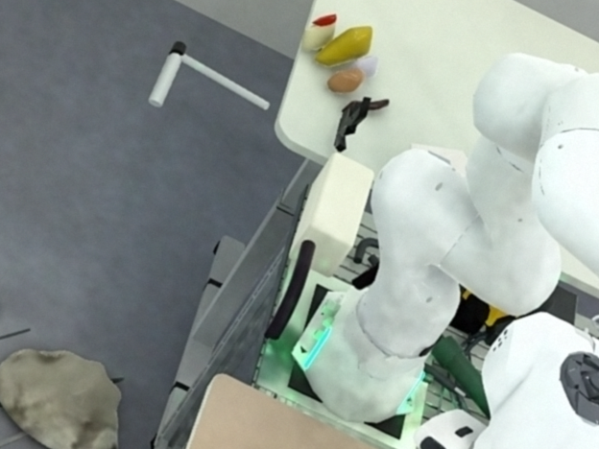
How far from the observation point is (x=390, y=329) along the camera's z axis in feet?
7.860

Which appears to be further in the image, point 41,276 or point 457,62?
point 41,276

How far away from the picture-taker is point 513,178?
216.2cm

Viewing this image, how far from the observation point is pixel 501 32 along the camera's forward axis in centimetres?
316.6

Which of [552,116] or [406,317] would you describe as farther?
[406,317]

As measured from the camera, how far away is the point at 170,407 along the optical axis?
3362 mm

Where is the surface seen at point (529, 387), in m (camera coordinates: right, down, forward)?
(0.201, 0.142, 1.639)

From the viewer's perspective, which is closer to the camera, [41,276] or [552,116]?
[552,116]

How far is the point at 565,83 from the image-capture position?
193.7 centimetres

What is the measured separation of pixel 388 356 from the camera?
2.422 m

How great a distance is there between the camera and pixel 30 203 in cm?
360.4

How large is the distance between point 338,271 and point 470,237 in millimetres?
452

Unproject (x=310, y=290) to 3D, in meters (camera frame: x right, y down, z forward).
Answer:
(0.016, 0.093, 2.632)

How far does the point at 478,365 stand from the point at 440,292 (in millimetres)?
354

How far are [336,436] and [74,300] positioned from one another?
4.196 ft

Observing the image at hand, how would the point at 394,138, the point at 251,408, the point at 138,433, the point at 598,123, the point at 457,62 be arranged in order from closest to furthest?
the point at 598,123, the point at 251,408, the point at 394,138, the point at 457,62, the point at 138,433

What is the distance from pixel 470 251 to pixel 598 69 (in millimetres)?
1034

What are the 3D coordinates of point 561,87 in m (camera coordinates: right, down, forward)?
(0.270, -0.141, 1.940)

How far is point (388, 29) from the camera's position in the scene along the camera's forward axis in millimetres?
3036

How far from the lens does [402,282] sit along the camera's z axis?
2.348 m

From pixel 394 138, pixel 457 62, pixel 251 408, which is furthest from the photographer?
pixel 457 62

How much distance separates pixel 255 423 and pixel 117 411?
44.87 inches

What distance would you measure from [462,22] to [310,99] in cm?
41.9
